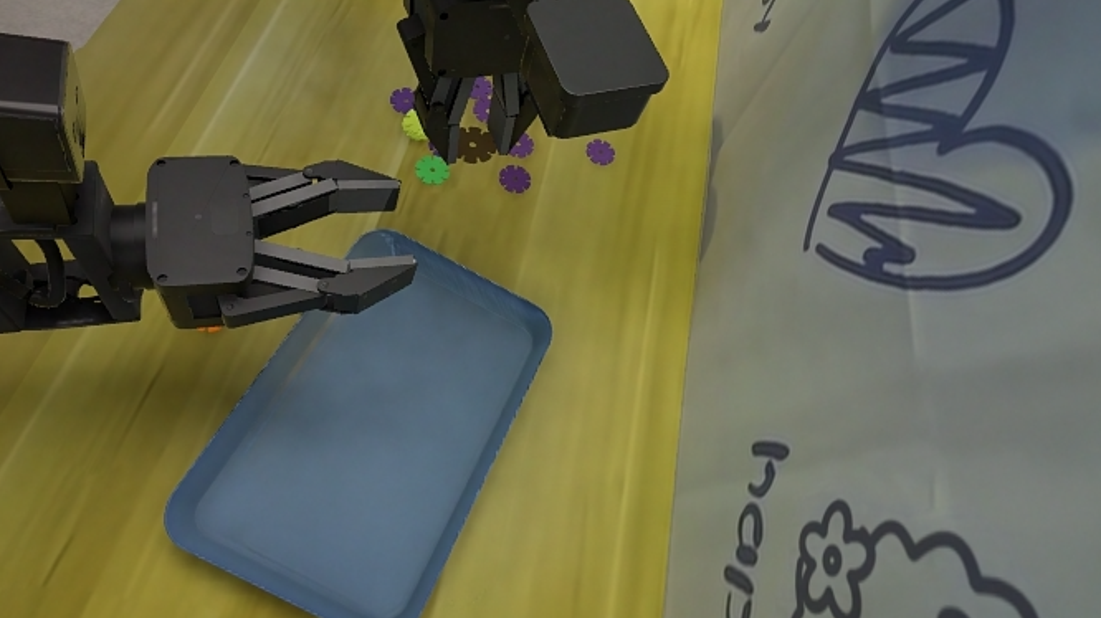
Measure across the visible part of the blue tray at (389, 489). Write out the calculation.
Physical size ≈ 27.1 cm
Edges: (275, 594), (445, 256)
Size in pixels = √((445 − 275)² + (594 − 256)²) = 378 px
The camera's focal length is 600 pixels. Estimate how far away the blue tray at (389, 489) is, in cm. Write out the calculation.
Distance = focal length × physical size / size in pixels = 600 × 27.1 / 378 = 43.0 cm
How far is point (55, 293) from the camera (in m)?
0.30
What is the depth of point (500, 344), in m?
0.52
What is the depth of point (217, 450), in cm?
41.4
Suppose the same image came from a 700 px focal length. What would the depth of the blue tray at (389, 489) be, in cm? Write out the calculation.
Distance = focal length × physical size / size in pixels = 700 × 27.1 / 378 = 50.2 cm
